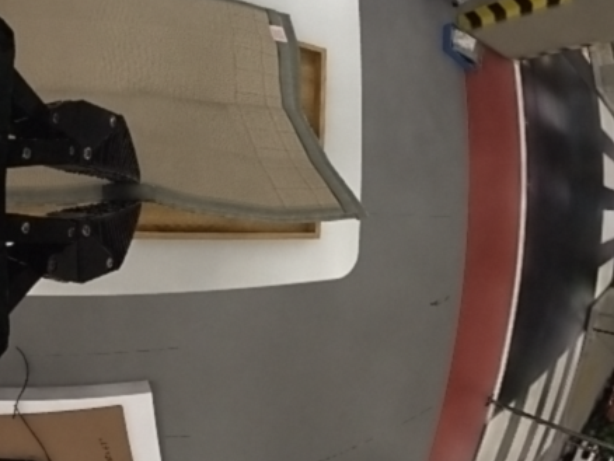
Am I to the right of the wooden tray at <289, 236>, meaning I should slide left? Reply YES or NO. NO
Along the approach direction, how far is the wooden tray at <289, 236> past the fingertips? About 25.0 cm
